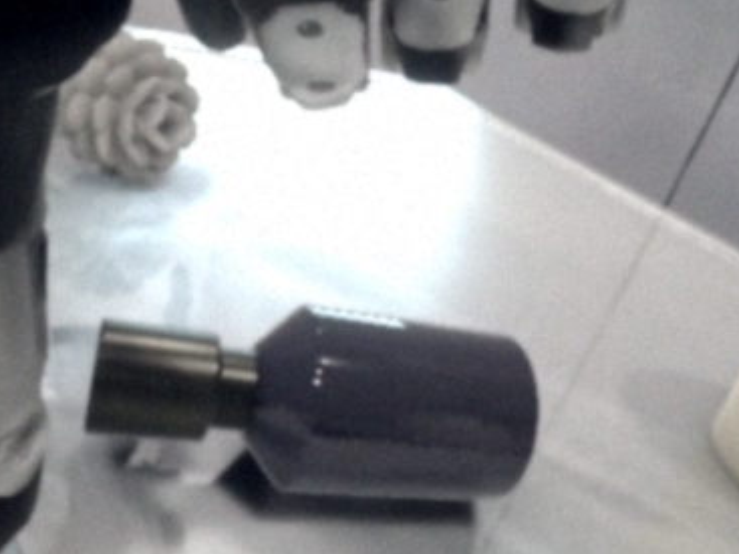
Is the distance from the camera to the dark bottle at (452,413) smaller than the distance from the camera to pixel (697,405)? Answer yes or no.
yes

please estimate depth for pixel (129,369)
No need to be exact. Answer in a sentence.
The camera is separated from pixel (129,369) by 14 cm.

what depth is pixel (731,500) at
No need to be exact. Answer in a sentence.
The camera's distance to pixel (731,500) comes out to 22 cm.

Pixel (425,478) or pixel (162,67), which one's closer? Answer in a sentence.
The nearer to the camera, of pixel (162,67) and pixel (425,478), is pixel (425,478).

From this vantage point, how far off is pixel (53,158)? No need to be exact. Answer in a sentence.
Along the camera's viewing axis, pixel (53,158) is 29 cm out.

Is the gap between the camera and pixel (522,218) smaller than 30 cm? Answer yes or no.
no

